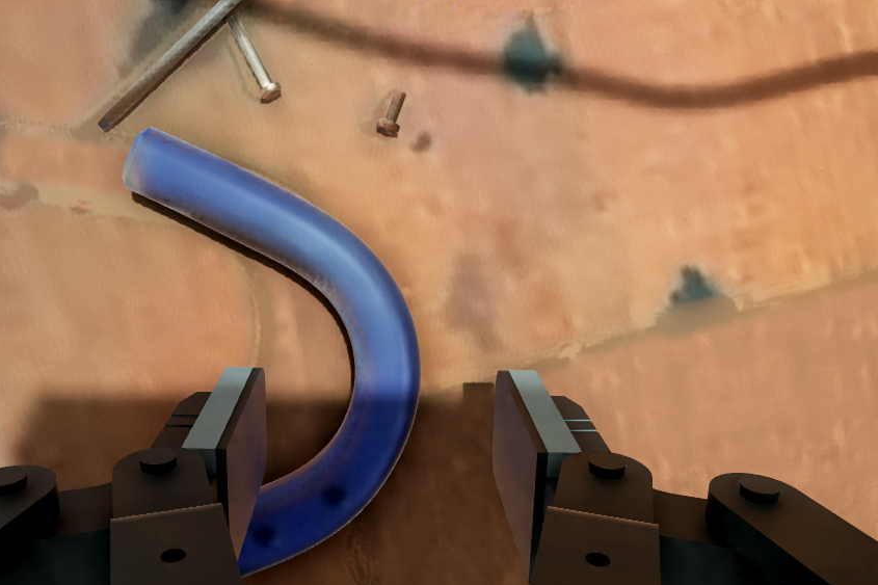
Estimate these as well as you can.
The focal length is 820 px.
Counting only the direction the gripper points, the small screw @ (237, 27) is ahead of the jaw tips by 4 cm.
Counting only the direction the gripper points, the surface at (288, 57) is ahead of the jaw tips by 5 cm.
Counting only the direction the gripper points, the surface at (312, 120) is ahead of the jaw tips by 4 cm.
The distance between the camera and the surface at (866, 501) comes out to 19 cm.
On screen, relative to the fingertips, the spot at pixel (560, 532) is lower.
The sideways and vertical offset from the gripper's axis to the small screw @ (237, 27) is 3 cm left and 7 cm up.
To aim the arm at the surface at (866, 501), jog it 11 cm right and 3 cm down.
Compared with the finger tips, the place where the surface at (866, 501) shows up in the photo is lower.
